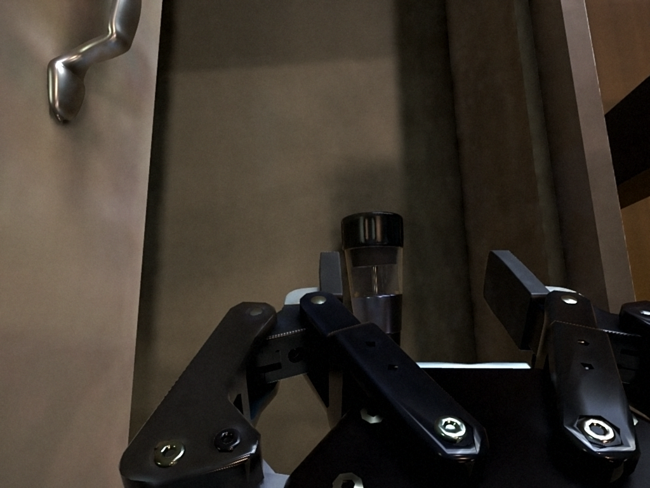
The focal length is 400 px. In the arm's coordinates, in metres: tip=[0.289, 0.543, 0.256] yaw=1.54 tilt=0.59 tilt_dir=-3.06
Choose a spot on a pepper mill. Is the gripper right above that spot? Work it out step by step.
Pepper mill: at (369, 248)
Going straight down, the gripper lands at: (385, 299)
Offset right in the picture: about -0.012 m
Offset up in the picture: about 0.045 m
Picture right, in the arm's axes = (cos(yaw), sin(yaw)) = (cos(1.54), sin(1.54)) = (0.031, 1.000)
Picture up, in the arm's axes = (-sin(yaw), cos(yaw)) = (-1.000, 0.031)
Move = offset right * picture right + offset up * picture up = -0.012 * (0.031, 1.000) + 0.045 * (-1.000, 0.031) = (-0.045, -0.011) m
Goal = tip + move = (0.289, 0.543) + (-0.045, -0.011) = (0.244, 0.532) m
Distance to move = sqrt((-0.045)^2 + (-0.011)^2) = 0.046 m
Lined up (within 0.02 m)? 0.046 >= 0.02, so no
